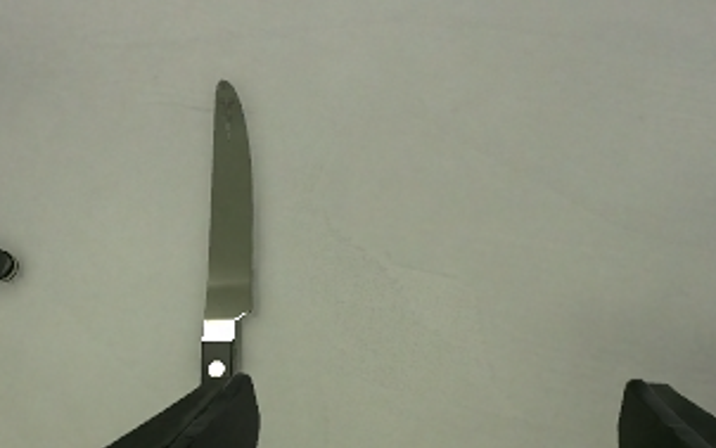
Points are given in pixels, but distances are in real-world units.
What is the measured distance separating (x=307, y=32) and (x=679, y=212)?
176mm

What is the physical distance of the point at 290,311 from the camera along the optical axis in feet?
1.211

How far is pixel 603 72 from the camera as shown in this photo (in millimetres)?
379

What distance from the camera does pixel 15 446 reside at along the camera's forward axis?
371 mm

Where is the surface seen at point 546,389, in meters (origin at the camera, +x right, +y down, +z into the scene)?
(0.072, 0.063, 0.342)

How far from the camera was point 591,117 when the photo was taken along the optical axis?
37.3 cm

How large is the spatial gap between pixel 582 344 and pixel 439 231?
0.238 feet

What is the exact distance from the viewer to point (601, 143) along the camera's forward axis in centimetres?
36.9

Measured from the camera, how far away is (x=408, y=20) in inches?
15.78

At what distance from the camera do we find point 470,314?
0.356 metres

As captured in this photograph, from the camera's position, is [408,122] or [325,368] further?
[408,122]

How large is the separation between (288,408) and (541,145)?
0.147 m

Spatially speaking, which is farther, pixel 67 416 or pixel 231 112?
pixel 231 112

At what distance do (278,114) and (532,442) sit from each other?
173 millimetres

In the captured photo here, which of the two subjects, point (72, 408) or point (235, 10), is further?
point (235, 10)

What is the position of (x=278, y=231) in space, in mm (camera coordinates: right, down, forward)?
(-32, 3, 381)

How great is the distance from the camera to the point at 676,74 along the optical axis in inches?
14.68

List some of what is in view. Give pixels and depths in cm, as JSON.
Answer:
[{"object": "knife", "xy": [231, 276], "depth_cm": 37.4}]
